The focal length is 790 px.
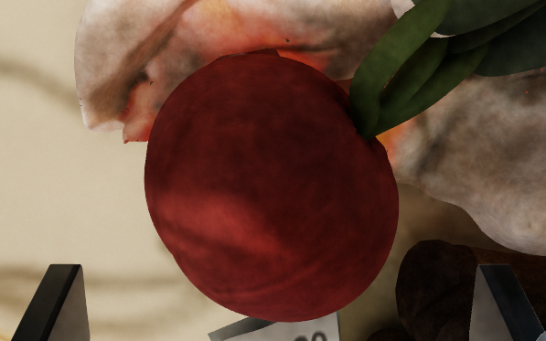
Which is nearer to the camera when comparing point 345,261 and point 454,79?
point 345,261

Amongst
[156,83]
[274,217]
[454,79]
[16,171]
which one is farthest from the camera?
[16,171]

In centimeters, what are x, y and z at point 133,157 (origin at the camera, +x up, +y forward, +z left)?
(0.5, 29.7, 5.2)

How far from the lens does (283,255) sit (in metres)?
0.196

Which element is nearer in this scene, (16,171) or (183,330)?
(16,171)

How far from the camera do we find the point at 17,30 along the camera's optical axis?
10.93 inches

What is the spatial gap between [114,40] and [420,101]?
0.087 metres

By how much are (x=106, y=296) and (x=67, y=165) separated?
0.193 feet

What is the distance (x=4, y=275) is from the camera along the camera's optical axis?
0.319 meters

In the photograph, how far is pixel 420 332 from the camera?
0.881 ft

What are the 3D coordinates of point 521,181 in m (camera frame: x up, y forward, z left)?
(-0.003, 0.245, -0.077)

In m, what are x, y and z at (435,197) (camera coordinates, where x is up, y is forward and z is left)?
(-0.009, 0.265, -0.055)

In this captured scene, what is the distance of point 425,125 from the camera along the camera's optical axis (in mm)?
255

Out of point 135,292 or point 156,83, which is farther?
point 135,292

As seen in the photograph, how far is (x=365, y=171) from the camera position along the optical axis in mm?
207

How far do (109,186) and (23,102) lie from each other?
0.144 feet

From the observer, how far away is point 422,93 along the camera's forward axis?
0.221 m

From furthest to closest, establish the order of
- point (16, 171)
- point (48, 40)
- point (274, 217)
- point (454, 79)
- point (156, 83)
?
point (16, 171)
point (48, 40)
point (156, 83)
point (454, 79)
point (274, 217)

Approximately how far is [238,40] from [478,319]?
0.389 feet

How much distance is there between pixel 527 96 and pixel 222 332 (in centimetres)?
12.4

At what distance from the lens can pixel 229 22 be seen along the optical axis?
243 millimetres

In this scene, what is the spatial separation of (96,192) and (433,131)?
0.426 feet

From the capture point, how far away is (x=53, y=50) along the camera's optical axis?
0.280 metres
